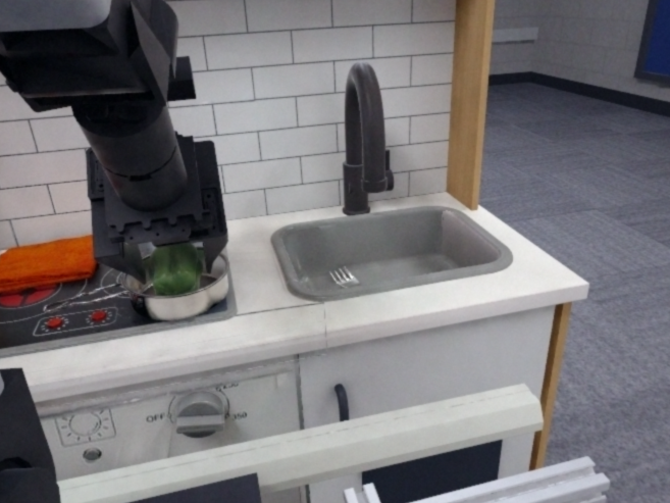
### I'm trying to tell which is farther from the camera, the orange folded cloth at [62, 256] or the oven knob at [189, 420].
orange folded cloth

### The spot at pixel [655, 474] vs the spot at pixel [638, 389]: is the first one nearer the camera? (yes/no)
yes

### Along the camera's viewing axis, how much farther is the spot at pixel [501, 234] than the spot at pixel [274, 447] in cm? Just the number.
27.4

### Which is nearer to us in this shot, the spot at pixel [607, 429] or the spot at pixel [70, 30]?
spot at pixel [70, 30]

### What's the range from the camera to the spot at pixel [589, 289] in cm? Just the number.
170.9

